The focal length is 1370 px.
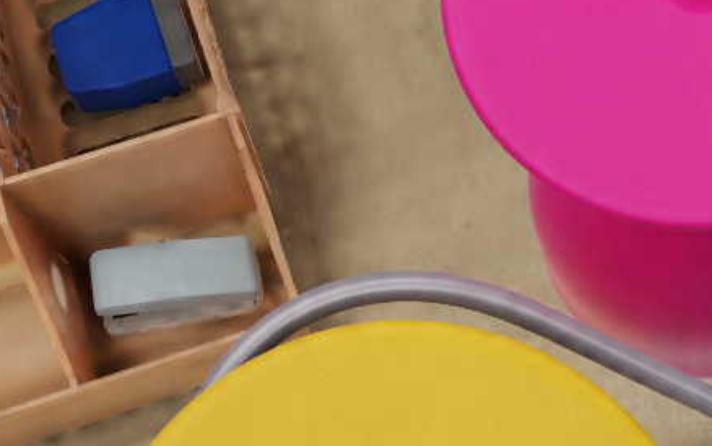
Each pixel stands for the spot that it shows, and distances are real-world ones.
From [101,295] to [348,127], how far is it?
12.5cm

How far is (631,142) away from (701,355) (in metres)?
0.132

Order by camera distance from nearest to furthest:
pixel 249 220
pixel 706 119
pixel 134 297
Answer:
pixel 706 119 < pixel 134 297 < pixel 249 220

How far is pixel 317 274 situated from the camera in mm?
544

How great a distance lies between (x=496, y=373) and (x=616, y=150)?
4.4 cm

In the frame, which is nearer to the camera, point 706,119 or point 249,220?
point 706,119

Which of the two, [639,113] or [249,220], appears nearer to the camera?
[639,113]

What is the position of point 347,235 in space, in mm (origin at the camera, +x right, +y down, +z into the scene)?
(-3, 5, 549)

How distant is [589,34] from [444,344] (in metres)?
0.058

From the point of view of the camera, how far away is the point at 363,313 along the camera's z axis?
21.14 inches

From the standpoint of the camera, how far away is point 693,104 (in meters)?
0.192

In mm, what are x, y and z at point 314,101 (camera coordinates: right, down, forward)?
(-17, -50, 571)

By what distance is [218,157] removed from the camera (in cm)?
49.8

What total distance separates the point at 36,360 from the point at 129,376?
60 millimetres

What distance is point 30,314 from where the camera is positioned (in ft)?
1.786

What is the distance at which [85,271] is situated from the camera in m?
0.549

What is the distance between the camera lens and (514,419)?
16.4 centimetres

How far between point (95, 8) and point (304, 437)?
427 mm

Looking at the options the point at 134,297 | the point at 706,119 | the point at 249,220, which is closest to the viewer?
the point at 706,119

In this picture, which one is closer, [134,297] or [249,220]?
[134,297]

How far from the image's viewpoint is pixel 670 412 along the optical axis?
0.513 m

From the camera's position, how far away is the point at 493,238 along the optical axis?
0.543 m

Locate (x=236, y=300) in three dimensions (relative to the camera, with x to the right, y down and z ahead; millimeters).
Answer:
(-44, 29, 520)
